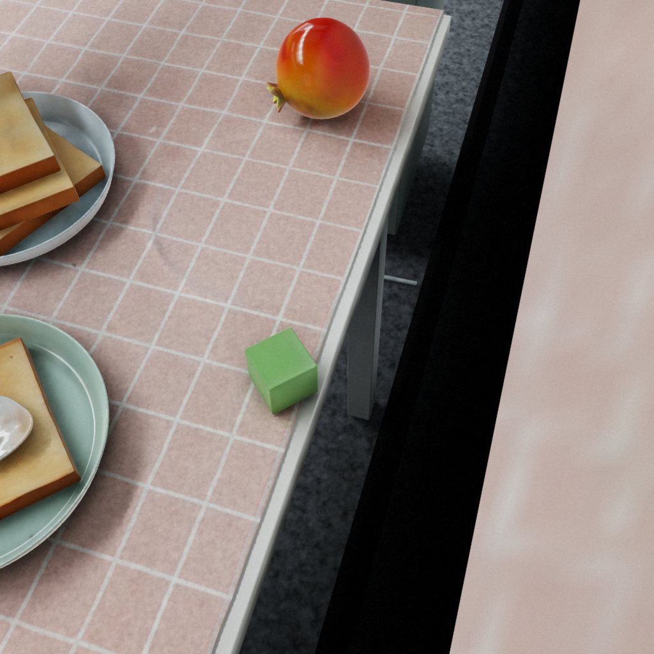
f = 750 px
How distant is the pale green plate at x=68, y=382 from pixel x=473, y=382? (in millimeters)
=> 949mm
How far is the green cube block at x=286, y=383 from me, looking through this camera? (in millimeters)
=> 463mm
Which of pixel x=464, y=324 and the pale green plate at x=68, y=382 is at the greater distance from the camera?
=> pixel x=464, y=324
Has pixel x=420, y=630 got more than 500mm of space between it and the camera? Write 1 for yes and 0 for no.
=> 1
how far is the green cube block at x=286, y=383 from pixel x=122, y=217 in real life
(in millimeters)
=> 216mm
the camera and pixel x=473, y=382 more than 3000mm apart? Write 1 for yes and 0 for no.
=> 0
